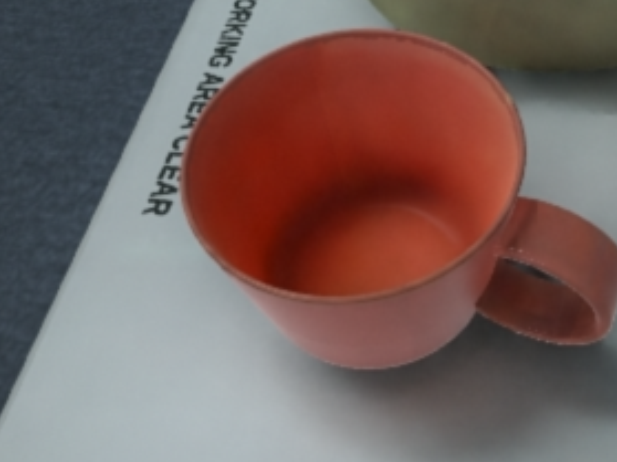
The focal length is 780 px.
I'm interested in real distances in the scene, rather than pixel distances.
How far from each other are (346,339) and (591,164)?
0.08m

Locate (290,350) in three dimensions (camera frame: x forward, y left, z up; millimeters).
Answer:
(158, 3, -24)

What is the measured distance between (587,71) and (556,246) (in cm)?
8.4

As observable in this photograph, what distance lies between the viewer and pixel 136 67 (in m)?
1.32

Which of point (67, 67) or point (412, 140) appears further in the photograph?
point (67, 67)

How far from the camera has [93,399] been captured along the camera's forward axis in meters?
0.16

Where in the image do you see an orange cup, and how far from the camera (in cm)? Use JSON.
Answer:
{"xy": [372, 173], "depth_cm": 17.1}

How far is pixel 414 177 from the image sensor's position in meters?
0.17

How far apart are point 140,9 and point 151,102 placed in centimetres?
128.0

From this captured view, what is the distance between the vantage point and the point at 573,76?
0.604ft

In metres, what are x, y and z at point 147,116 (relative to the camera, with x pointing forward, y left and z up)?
(0.202, 0.041, 0.030)

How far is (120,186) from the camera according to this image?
0.19 m

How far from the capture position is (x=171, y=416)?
0.509 ft

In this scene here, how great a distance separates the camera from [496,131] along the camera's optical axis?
136mm

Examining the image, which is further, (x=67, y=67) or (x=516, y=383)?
(x=67, y=67)

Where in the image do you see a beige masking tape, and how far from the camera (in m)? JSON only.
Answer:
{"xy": [469, 9], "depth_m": 0.178}

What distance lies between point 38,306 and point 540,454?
40.58 inches

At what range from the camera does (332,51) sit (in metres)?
0.15
